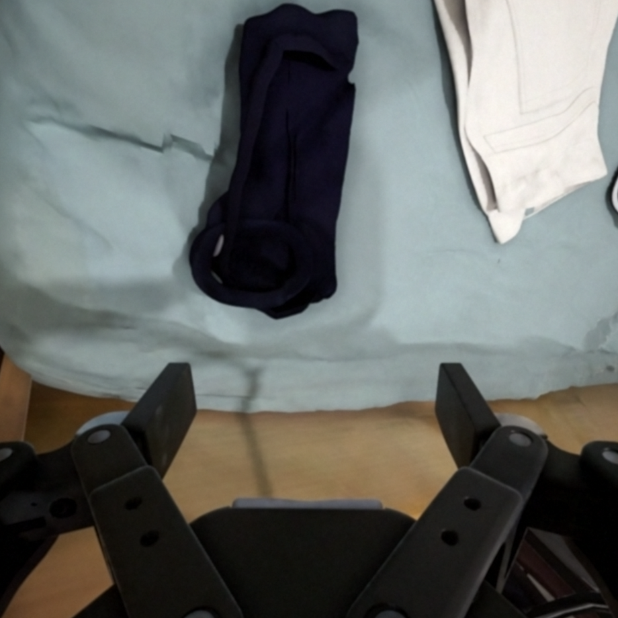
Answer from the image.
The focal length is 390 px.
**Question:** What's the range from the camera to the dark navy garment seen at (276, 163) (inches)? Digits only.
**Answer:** 11.2

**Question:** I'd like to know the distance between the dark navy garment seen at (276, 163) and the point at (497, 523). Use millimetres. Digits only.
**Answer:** 268

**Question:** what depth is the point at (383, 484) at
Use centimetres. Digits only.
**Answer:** 37.4

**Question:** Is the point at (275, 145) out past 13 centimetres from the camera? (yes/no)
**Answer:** yes

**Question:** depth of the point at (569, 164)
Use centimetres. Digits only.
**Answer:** 44.5

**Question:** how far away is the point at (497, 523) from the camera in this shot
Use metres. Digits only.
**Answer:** 0.063

